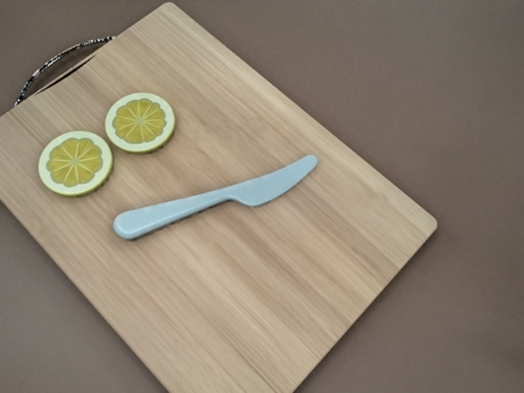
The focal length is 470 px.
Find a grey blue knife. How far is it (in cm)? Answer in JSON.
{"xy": [153, 215], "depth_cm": 36.7}
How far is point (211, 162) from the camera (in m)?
0.396
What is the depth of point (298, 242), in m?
0.371
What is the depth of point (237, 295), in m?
0.354
